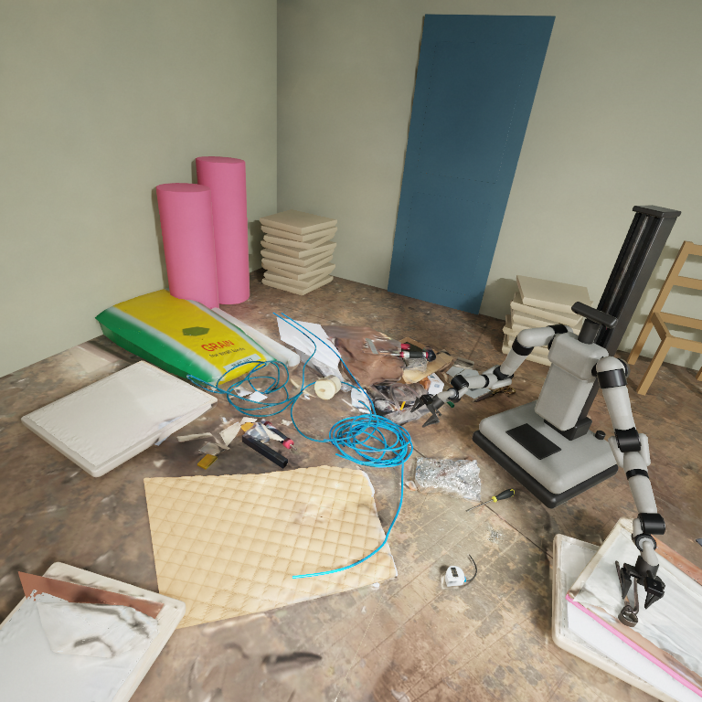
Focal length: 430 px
What's the camera depth reading for the tan quilted mat located at (303, 511) in m? Digits only.
1.74
What is the depth value of point (125, 317) in m? Digits only.
2.72
Please report the distance between the lens and point (620, 271). [m] Digits only.
1.66
How much more depth does point (394, 391) have than point (621, 622) in m? Digits only.
1.14
What depth does the camera see the blue hose located at (360, 462) at in m? Digits only.
1.97
how far away is point (243, 547) from the camera in this shot
[m] Digits only.
1.58
Would you say point (677, 568) or point (78, 415) is farther from the camera?
point (78, 415)
Estimate the true distance between the blue hose located at (360, 462) and the tan quilted mat located at (303, 511). [m] Digits only.
0.36
